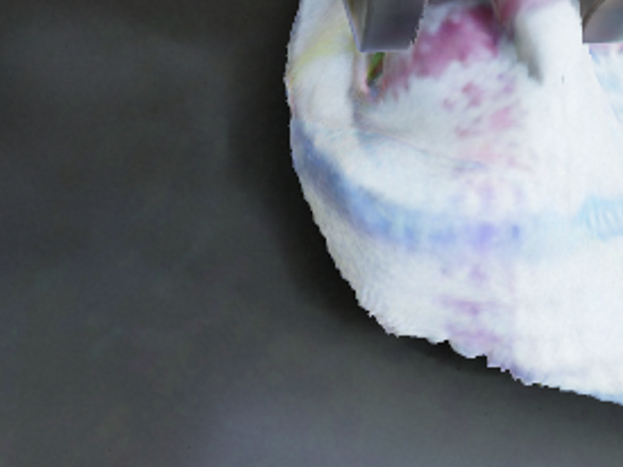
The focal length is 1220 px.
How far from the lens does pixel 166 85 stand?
19.9cm

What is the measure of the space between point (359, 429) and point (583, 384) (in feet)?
0.11

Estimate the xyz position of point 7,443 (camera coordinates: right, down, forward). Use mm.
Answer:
(-45, 31, 179)

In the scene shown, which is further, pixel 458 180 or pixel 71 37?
pixel 71 37

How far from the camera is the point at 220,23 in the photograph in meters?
0.20

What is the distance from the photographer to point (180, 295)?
0.19 metres

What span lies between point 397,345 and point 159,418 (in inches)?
1.53

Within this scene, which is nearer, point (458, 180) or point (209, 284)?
point (458, 180)

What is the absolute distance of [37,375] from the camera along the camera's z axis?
0.18 m

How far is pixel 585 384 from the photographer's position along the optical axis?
179mm

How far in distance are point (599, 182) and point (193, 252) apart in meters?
0.06

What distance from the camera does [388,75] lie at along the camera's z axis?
0.18 meters

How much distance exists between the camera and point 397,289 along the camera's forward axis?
17.5 cm

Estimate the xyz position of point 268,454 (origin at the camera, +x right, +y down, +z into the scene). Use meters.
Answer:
(-0.007, 0.033, 0.185)

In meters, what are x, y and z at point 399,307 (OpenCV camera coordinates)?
(0.012, 0.010, 0.176)

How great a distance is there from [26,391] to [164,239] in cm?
3.2

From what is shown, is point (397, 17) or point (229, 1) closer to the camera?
point (397, 17)

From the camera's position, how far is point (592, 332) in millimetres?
177

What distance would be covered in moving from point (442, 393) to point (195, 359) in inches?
1.52

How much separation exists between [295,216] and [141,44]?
0.04m

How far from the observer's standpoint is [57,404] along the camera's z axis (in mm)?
182
